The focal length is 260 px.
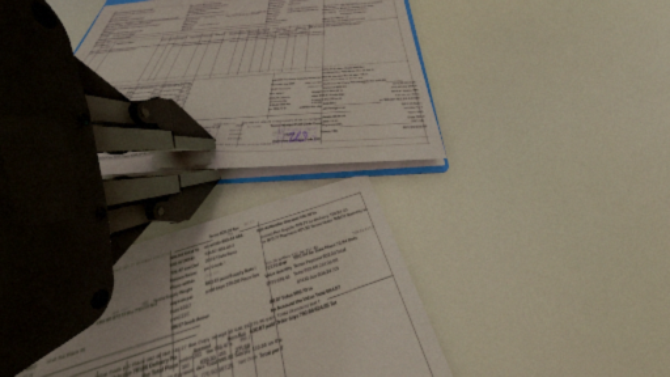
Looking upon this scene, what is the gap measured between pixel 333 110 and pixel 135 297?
15.6 cm

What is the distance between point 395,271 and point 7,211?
13.3 cm

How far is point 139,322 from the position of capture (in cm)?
13.3

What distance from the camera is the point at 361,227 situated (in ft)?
0.48

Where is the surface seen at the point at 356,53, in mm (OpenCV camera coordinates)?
(17, -105, 200)

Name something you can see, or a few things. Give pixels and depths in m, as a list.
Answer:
- blue ring binder (381, 170): 0.160 m

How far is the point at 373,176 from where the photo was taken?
160 mm

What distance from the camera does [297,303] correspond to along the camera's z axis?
131mm

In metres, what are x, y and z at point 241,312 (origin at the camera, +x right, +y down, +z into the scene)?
(-0.048, 0.063, 0.131)

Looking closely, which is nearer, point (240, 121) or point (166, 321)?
point (166, 321)

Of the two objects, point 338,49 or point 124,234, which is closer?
point 124,234

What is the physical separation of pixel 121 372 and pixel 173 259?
0.177 ft

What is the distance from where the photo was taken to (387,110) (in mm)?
167

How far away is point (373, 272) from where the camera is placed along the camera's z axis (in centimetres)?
13.4

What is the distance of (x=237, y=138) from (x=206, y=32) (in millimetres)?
139

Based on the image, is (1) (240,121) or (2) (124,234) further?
(1) (240,121)

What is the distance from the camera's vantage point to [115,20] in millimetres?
251

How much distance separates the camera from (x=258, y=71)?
19.7 cm
